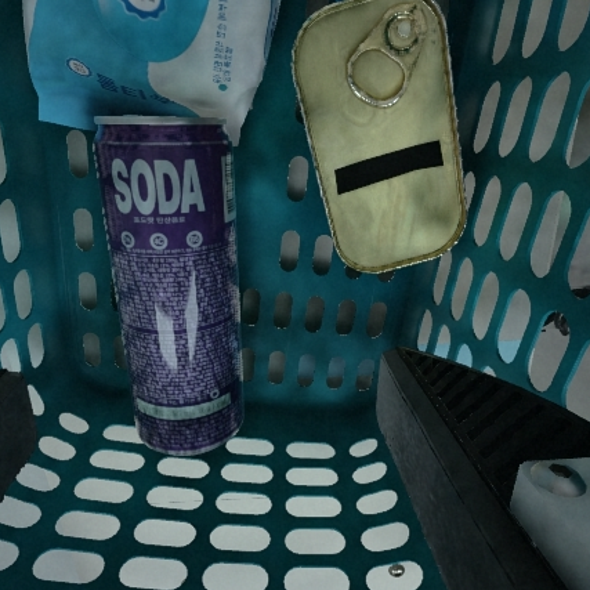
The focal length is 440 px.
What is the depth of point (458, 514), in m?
0.075
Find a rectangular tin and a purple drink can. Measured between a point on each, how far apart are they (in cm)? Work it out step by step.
Rectangular tin: at (379, 169), depth ≈ 17.3 cm
Purple drink can: at (177, 299), depth ≈ 18.3 cm
Difference in the image plane ≈ 9.7 cm
Depth difference = 18.3 - 17.3 = 1.0 cm
Total distance = sqrt(difference in the image plane^2 + depth difference^2) = sqrt(9.7^2 + 1.0^2) = 9.8 cm
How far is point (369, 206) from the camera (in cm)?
17.9
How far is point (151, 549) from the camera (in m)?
0.189
